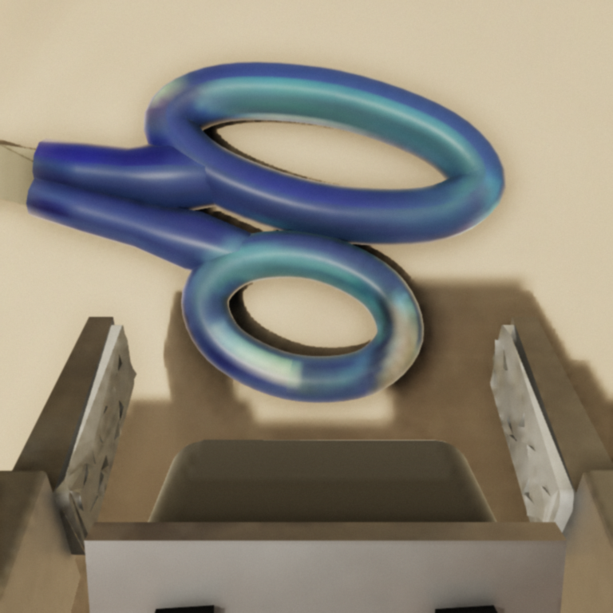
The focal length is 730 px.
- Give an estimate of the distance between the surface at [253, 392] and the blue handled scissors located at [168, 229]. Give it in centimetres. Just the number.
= 4.2
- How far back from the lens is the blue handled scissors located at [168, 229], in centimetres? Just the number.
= 15.8
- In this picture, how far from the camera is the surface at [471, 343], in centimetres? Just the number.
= 17.0
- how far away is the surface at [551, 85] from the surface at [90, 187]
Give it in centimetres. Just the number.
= 11.1
